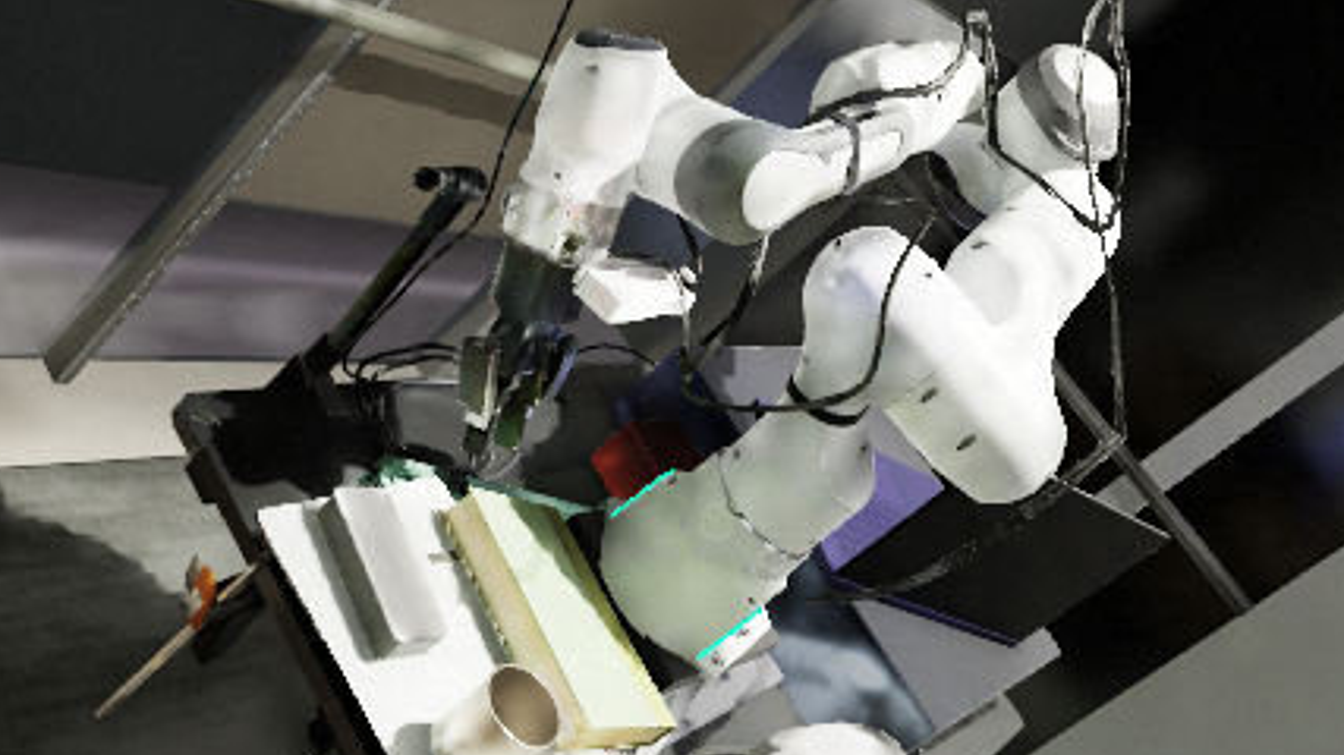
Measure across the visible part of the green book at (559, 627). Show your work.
Physical size ≈ 22.5 cm
Endpoints: (491, 491), (620, 748)
Size in the image = √((620 − 491)² + (748 − 491)²) = 288 px
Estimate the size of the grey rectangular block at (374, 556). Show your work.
Physical size ≈ 13.1 cm
Endpoints: (346, 488), (415, 653)
Size in the image = √((415 − 346)² + (653 − 488)²) = 179 px
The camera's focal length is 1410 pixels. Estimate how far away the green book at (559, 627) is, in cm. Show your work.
Depth = focal length × physical size ÷ size in the image = 1410 × 22.5 ÷ 288 = 110.2 cm
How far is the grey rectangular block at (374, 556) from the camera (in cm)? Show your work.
Depth = focal length × physical size ÷ size in the image = 1410 × 13.1 ÷ 179 = 103.2 cm
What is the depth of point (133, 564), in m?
2.203
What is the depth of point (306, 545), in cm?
101.1
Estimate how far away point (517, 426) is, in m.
1.184
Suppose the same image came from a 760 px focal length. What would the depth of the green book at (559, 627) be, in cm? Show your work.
Depth = focal length × physical size ÷ size in the image = 760 × 22.5 ÷ 288 = 59.4 cm
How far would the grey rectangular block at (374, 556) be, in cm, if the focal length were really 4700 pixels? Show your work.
Depth = focal length × physical size ÷ size in the image = 4700 × 13.1 ÷ 179 = 344.0 cm
